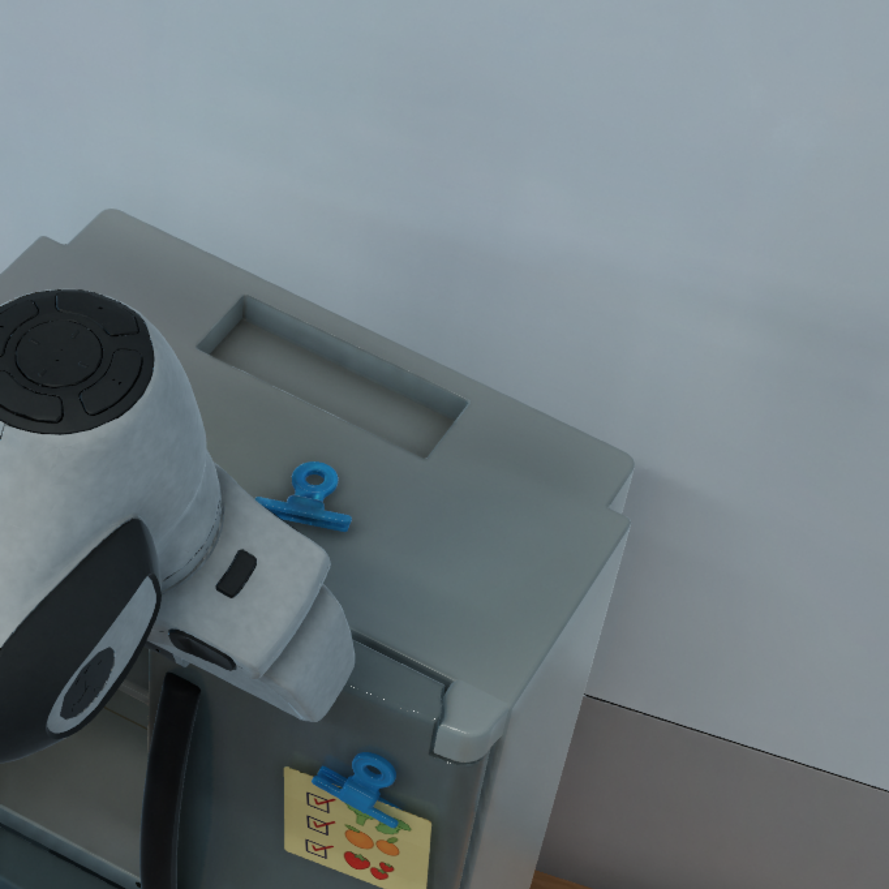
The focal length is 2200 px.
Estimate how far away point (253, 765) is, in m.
1.176
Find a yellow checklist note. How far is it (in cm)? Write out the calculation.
Pixel: (338, 837)
Endpoints: (284, 808), (428, 863)
Size in pixels = sqrt((428 - 284)**2 + (863 - 808)**2) = 154 px
True size ~ 8.4 cm
Depth = focal length * true size / size in pixels = 2200 * 8.4 / 154 = 120.0 cm
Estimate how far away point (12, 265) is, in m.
1.235
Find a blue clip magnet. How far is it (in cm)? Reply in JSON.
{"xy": [304, 505], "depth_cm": 115.4}
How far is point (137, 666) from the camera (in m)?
1.312
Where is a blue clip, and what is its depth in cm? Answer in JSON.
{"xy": [364, 797], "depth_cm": 114.4}
